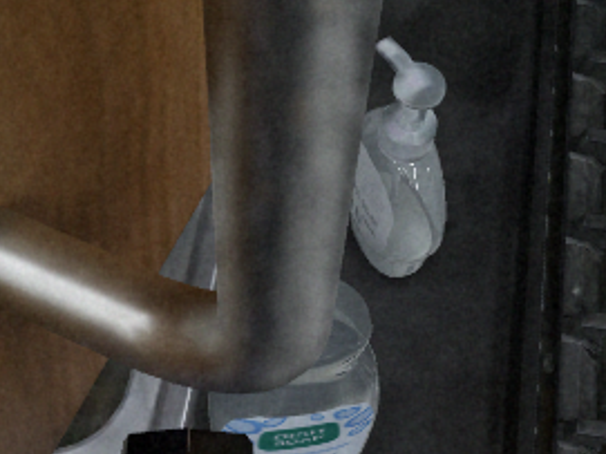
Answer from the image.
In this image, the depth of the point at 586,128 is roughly 65.9 centimeters.
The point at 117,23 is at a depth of 11.2 centimeters.
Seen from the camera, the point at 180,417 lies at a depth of 67.1 centimeters.
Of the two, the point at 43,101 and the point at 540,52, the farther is the point at 540,52.
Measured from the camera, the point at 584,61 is 68.7 centimeters away.
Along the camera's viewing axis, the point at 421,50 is 81.5 centimeters out.
